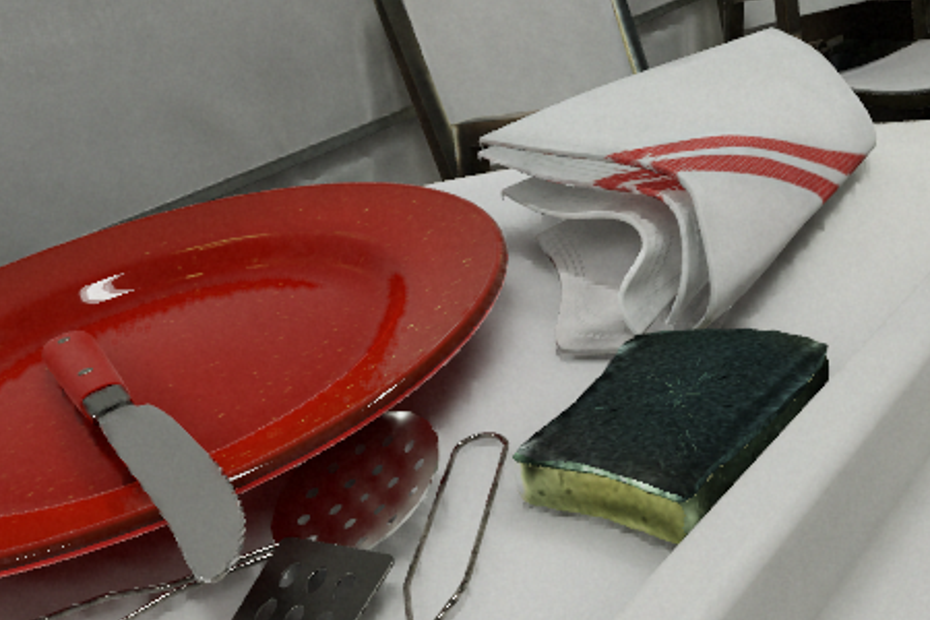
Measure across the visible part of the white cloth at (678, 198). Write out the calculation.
Real span ≈ 13.7 cm
Endpoints: (545, 254), (870, 119)
Span in pixels = √((870 − 545)² + (254 − 119)²) = 352 px
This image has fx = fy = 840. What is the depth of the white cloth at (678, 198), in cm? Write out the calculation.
Distance = focal length × real span ÷ span in pixels = 840 × 13.7 ÷ 352 = 32.7 cm
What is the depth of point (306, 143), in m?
1.304
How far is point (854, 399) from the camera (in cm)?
15.4
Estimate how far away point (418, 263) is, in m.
0.298
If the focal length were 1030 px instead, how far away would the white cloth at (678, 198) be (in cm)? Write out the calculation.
Distance = focal length × real span ÷ span in pixels = 1030 × 13.7 ÷ 352 = 40.1 cm
